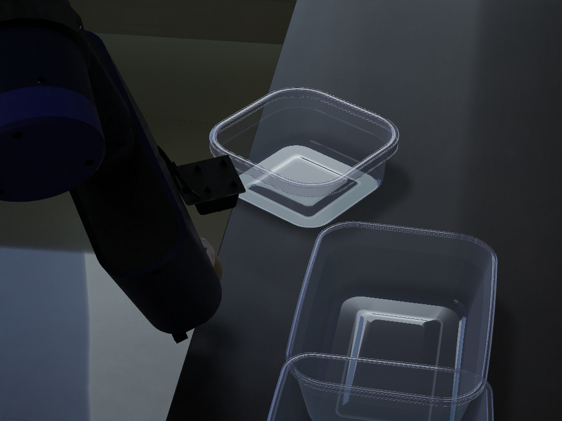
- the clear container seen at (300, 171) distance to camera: 1.1 m.
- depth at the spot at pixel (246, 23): 2.8 m.
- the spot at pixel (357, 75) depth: 1.3 m.
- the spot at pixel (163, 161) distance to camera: 0.8 m.
